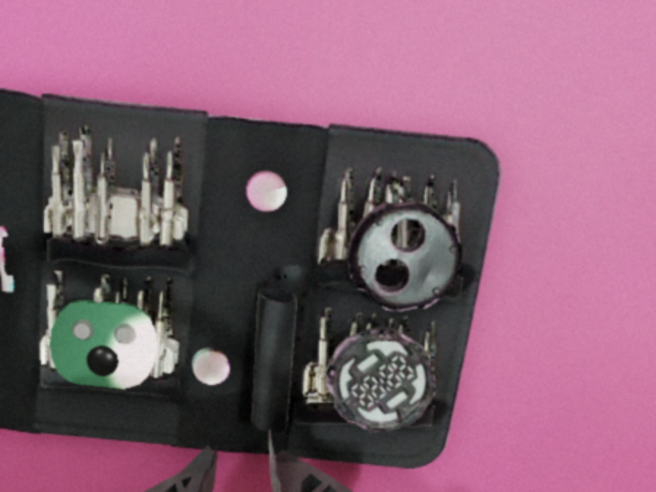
**Please report the distance between the lens and the green white circuit board at x=91, y=337.
A. 20 cm
B. 11 cm**
A.

**Camera-to-point at x=138, y=440 range?
A. 14 cm
B. 34 cm
C. 22 cm**
C.

**the depth at the round watch display disc at x=359, y=385?
A. 21 cm
B. 32 cm
C. 14 cm**
A.

